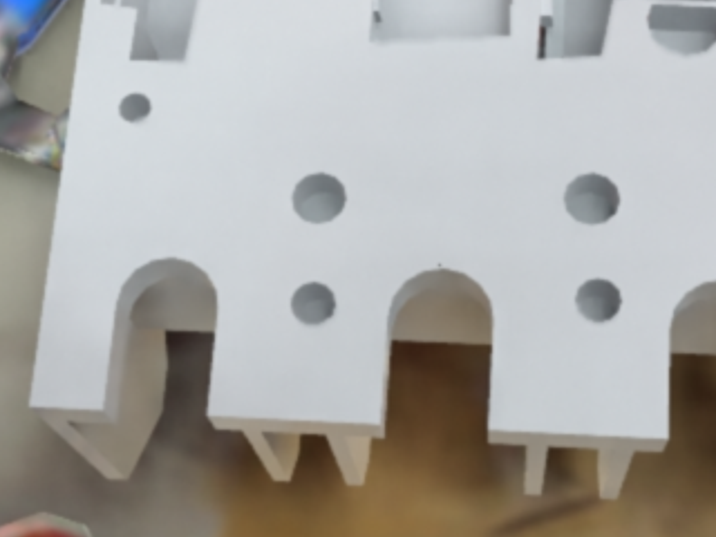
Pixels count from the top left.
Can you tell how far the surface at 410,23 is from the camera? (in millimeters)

159mm

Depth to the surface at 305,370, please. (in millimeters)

143mm

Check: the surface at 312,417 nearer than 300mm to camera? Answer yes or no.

yes

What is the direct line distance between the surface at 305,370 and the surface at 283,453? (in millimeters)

21mm

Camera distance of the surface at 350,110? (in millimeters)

151mm

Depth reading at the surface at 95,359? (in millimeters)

145mm

